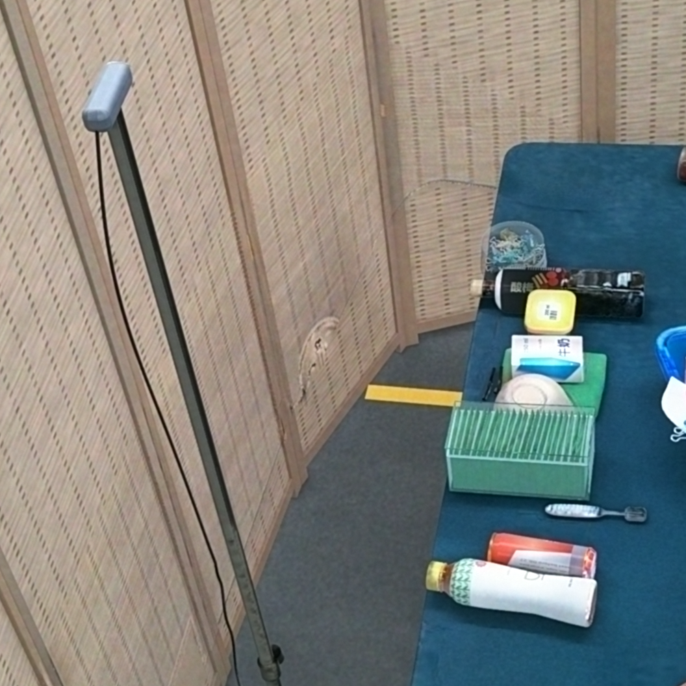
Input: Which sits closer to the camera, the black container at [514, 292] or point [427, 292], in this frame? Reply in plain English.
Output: That would be the black container at [514, 292].
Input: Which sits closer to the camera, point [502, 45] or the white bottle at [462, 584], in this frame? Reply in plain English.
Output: That would be the white bottle at [462, 584].
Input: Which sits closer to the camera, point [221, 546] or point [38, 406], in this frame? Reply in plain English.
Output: That would be point [38, 406].
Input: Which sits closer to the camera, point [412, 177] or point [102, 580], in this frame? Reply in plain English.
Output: That would be point [102, 580].
